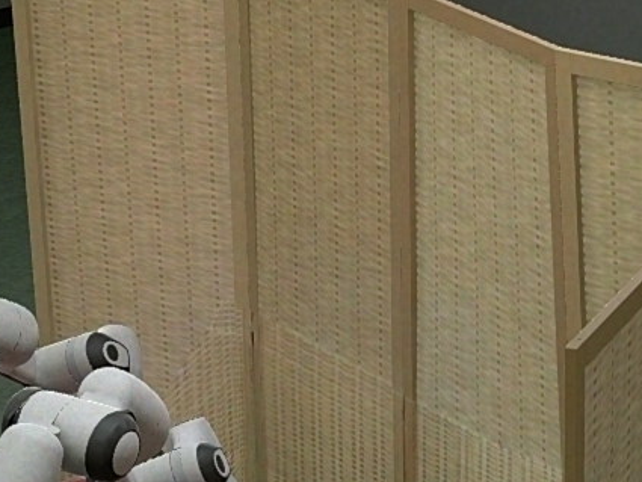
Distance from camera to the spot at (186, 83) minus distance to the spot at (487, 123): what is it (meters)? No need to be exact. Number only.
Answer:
0.8
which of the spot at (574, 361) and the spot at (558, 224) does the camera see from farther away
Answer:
spot at (558, 224)
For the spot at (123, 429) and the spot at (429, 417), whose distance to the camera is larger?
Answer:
spot at (429, 417)
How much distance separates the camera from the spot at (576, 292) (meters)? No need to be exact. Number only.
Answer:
4.2
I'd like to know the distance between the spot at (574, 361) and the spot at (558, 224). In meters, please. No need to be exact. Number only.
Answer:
1.3
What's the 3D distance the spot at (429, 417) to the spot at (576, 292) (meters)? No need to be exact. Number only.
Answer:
0.6
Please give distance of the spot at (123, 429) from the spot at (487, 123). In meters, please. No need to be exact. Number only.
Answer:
1.0
